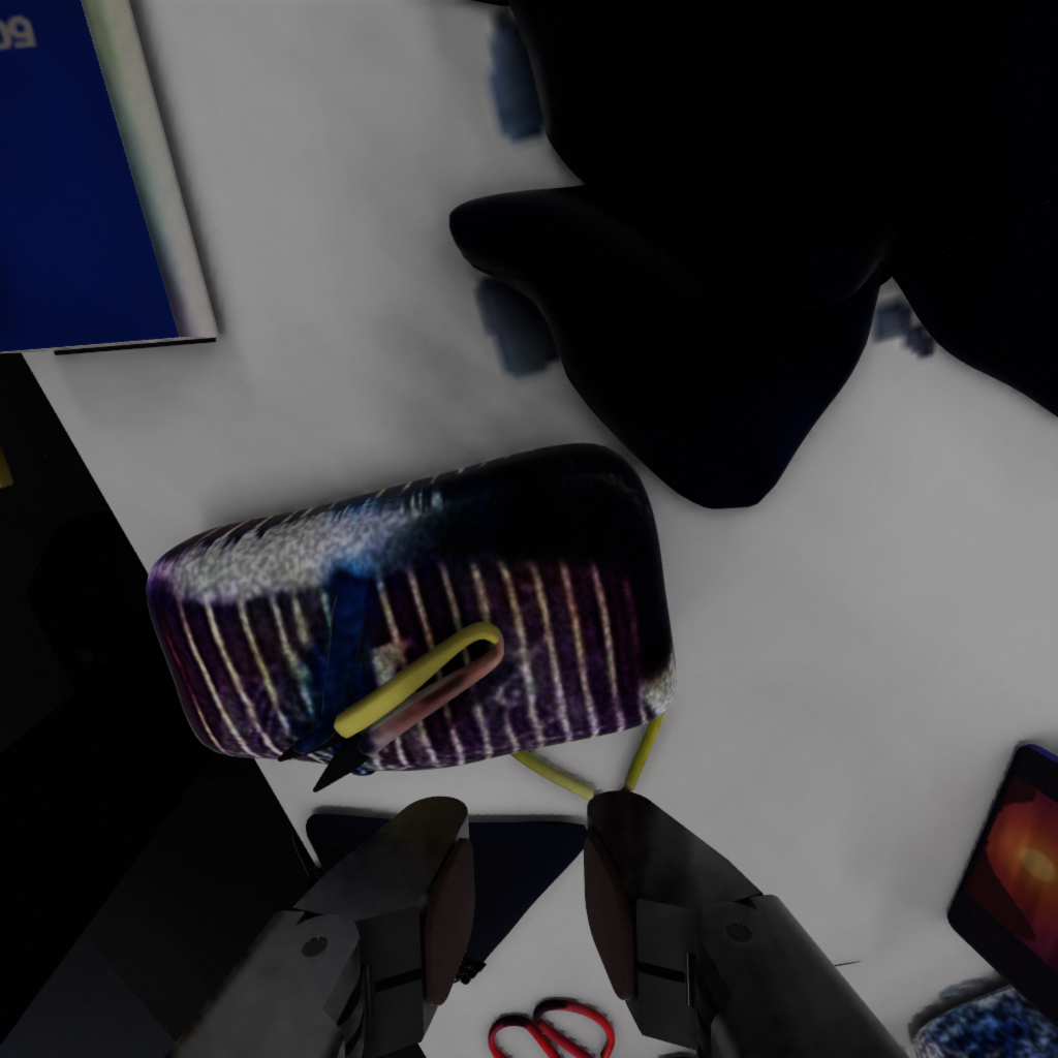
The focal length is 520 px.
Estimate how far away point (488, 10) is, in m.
0.197
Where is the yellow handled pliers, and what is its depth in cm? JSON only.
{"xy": [567, 784], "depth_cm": 31.9}
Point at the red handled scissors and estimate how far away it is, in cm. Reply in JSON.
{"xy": [560, 1004], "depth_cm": 40.3}
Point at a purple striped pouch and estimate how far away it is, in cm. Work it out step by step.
Position in the image: (377, 581)
Edges: (173, 680), (663, 571)
Apparent size = √((663 − 173)² + (680 − 571)²) = 502 px
Actual size ≈ 20.3 cm
Depth = focal length × actual size ÷ apparent size = 520 × 20.3 ÷ 502 = 21.0 cm
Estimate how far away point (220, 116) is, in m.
0.207
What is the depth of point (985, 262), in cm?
20.6
